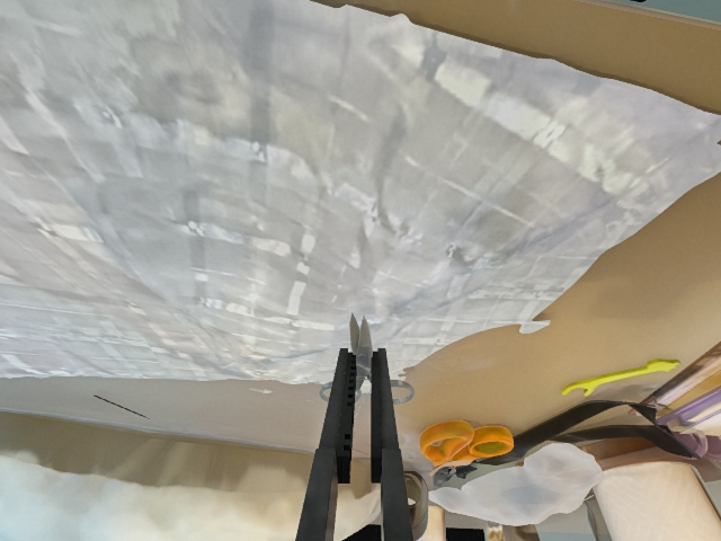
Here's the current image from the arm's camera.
> Looking at this photo, what's the depth of the black strap seen at 539,434? Answer in a sentence.
The photo places the black strap seen at 539,434 at a depth of 12 in.
> Looking at this photo, what's the depth of the book seen at 718,362? Answer in a sentence.
The photo places the book seen at 718,362 at a depth of 8 in.
> Looking at this photo, what's the depth of the small silver scissors seen at 358,343? Answer in a sentence.
The photo places the small silver scissors seen at 358,343 at a depth of 5 in.
> Looking at this photo, what's the depth of the orange-handled scissors seen at 461,443? Answer in a sentence.
The photo places the orange-handled scissors seen at 461,443 at a depth of 12 in.
> Looking at this photo, what's the depth of the spot at pixel 347,204? Answer in a sentence.
The photo places the spot at pixel 347,204 at a depth of 5 in.
